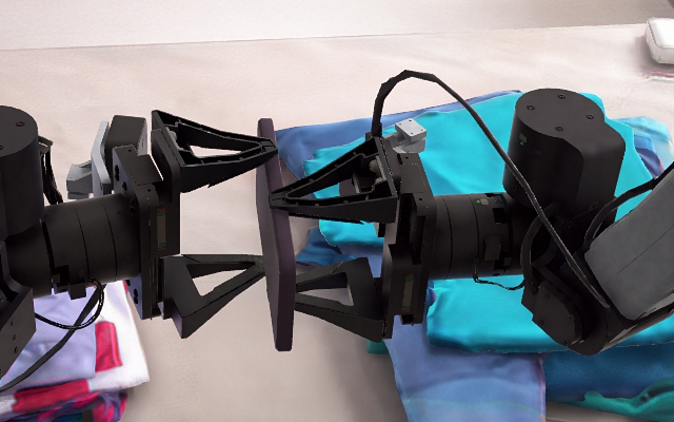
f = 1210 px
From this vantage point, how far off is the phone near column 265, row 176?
80.0 centimeters

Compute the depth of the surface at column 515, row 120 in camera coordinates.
76.2 centimeters

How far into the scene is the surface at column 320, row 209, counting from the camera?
75.8 centimeters

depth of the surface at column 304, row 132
116.3 centimeters

